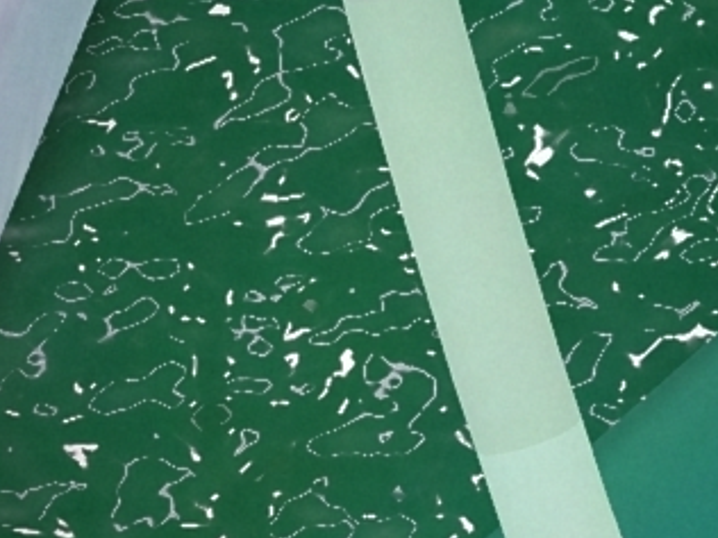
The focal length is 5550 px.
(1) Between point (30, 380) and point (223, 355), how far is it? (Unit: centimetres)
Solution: 1.8 cm
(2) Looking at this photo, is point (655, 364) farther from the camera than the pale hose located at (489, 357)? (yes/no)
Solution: yes
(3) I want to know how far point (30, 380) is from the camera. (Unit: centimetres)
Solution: 51.5 cm
